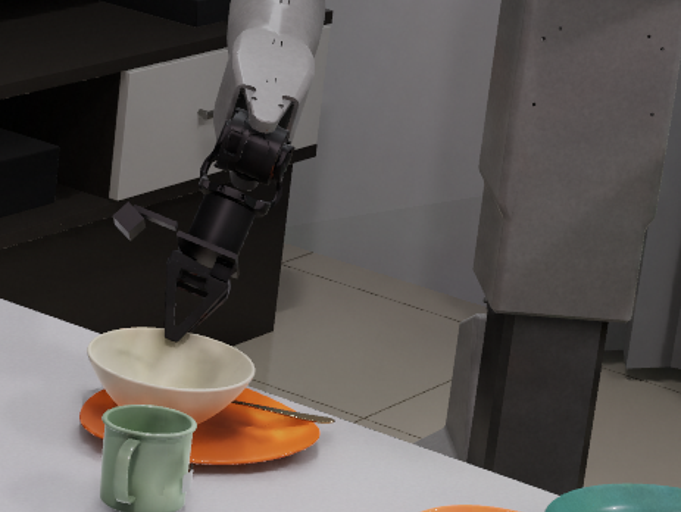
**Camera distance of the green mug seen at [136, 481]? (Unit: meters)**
Approximately 2.71 m.

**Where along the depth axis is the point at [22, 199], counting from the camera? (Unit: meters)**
Approximately 4.81 m.

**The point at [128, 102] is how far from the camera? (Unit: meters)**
Approximately 4.88 m.

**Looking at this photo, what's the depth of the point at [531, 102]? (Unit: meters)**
Approximately 3.29 m.

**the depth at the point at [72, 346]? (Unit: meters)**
Approximately 3.14 m.

